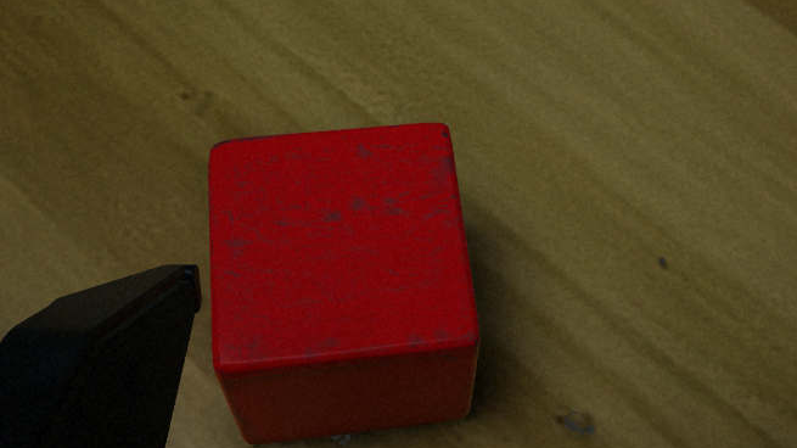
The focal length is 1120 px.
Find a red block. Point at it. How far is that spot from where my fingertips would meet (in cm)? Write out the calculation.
Where the fingertips would meet: pixel (540, 293), depth ≈ 12.6 cm
Red block: pixel (389, 323), depth ≈ 16.9 cm
Forward = object depth - fingertip depth = 16.9 - 12.6 = 4.3 cm
Right of the fingertips ≈ -2.0 cm
Down from the fingertips ≈ 1.0 cm
Total distance = √(forward² + right² + down²) = √(4.3² + (-2.0)² + 1.0²) = 4.8 cm
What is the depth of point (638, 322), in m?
0.214
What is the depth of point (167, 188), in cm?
22.4
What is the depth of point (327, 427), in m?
0.194
